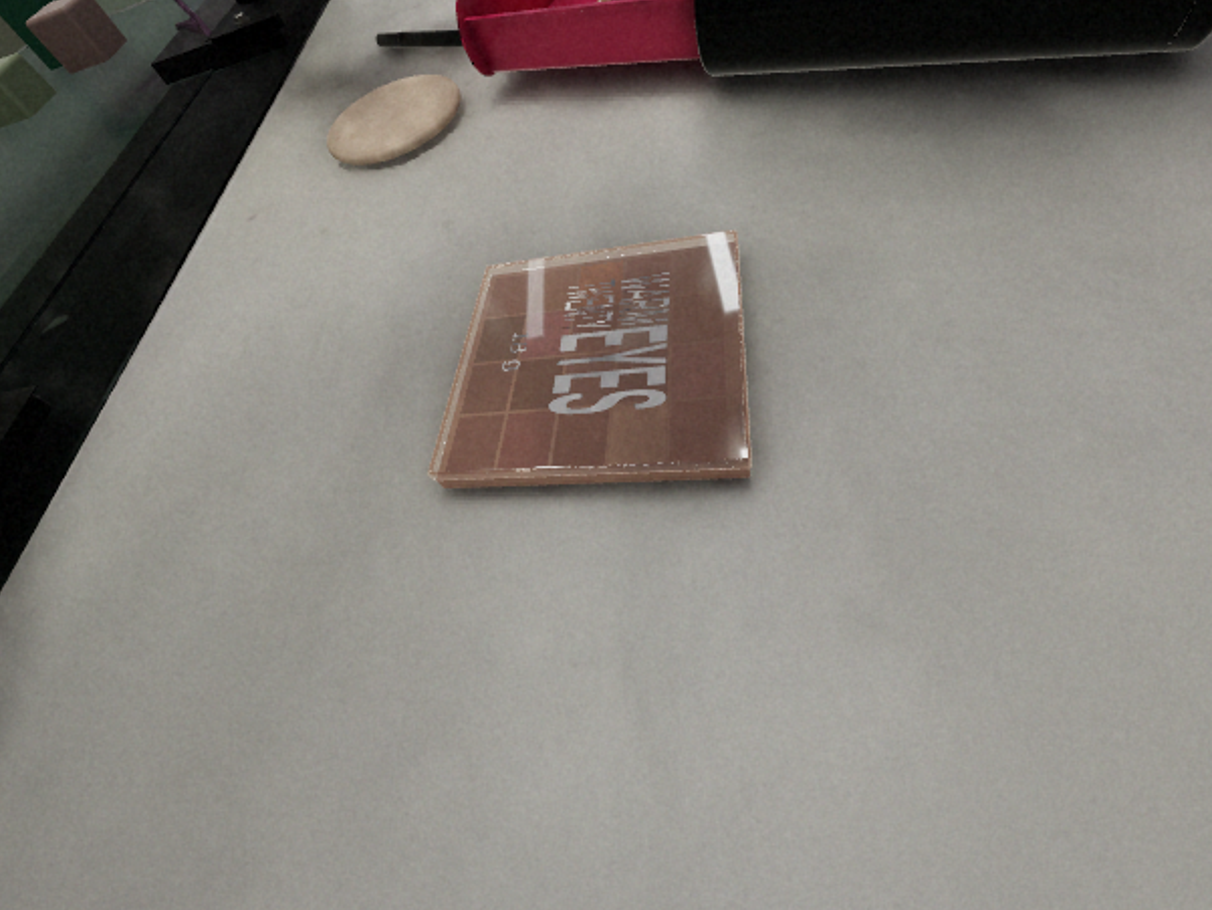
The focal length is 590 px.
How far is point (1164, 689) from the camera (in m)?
0.129
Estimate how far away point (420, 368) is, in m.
0.249
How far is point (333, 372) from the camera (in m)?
0.263
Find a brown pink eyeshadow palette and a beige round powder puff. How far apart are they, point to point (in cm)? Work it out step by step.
Brown pink eyeshadow palette: at (632, 315), depth ≈ 21.7 cm
Beige round powder puff: at (382, 118), depth ≈ 37.4 cm
Offset in the image plane ≈ 21.2 cm
Depth offset = 37.4 - 21.7 = 15.7 cm
Straight-line distance = √(offset in the image plane² + depth offset²) = √(21.2² + 15.7²) = 26.4 cm
